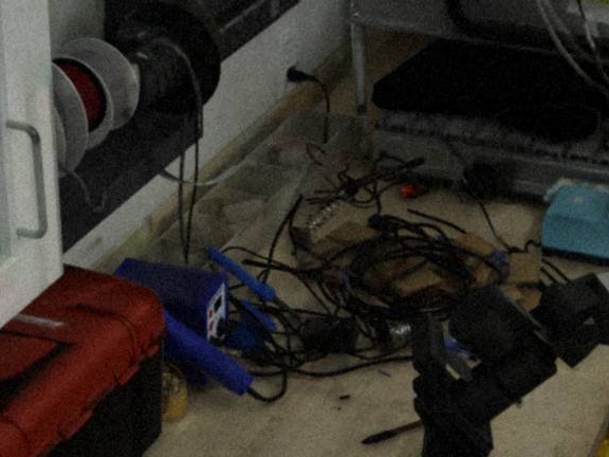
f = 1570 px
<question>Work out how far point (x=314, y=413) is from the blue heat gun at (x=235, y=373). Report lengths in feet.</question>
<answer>Approximately 0.4 feet</answer>
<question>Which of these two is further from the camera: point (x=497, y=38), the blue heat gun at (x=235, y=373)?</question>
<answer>Point (x=497, y=38)</answer>
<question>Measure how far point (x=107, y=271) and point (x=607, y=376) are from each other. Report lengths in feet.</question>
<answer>Approximately 2.5 feet</answer>
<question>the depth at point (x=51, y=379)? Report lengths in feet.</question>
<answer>Approximately 5.9 feet</answer>
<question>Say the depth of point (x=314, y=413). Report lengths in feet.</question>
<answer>Approximately 7.0 feet</answer>
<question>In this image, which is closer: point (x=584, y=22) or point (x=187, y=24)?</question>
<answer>Point (x=187, y=24)</answer>
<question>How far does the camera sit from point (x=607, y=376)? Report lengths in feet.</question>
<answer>Approximately 7.3 feet</answer>
